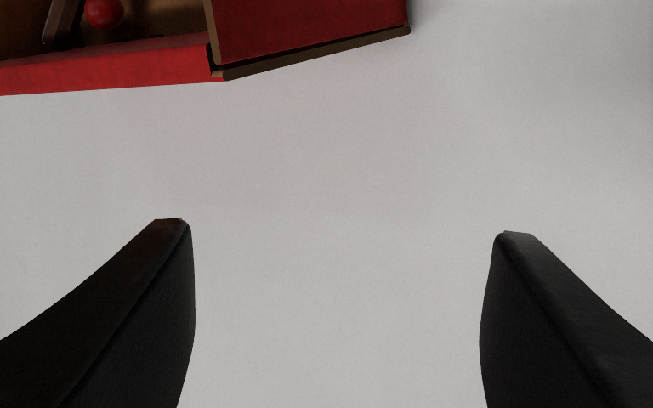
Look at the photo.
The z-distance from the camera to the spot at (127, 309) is 90 mm.
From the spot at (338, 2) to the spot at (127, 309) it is 130 mm.
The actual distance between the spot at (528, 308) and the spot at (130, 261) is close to 51 mm.
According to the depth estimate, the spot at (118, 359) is 87 mm from the camera.
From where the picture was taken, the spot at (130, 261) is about 100 mm away.
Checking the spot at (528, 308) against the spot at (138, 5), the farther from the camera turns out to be the spot at (138, 5).
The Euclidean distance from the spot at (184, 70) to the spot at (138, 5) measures 130 mm.
